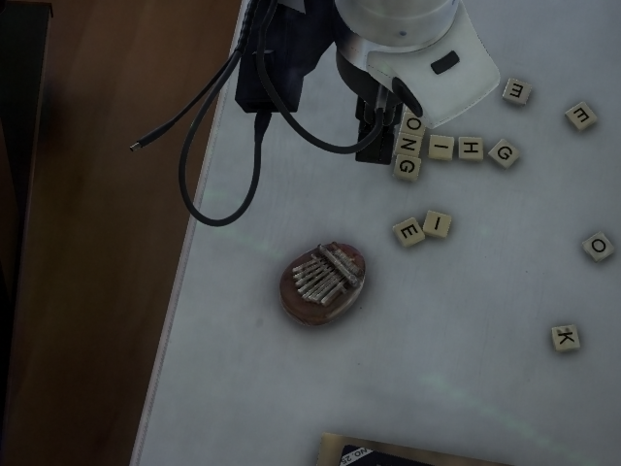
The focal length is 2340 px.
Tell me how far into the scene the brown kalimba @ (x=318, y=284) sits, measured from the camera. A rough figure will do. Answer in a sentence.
That's 1.8 m.

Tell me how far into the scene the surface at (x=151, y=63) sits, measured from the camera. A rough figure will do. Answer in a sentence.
That's 2.6 m.

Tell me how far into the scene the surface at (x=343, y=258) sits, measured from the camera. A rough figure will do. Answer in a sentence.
That's 1.8 m.

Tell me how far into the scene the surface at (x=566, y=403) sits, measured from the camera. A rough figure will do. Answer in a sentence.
That's 1.8 m.

